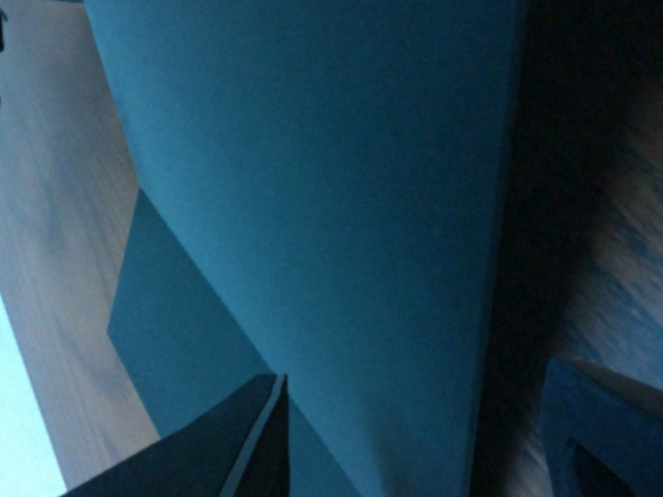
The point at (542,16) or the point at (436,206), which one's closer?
The point at (436,206).

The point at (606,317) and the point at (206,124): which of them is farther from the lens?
The point at (206,124).

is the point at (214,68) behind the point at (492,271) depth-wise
Yes.

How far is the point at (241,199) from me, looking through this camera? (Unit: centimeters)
17 centimetres.

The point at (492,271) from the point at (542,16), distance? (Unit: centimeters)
7 centimetres.

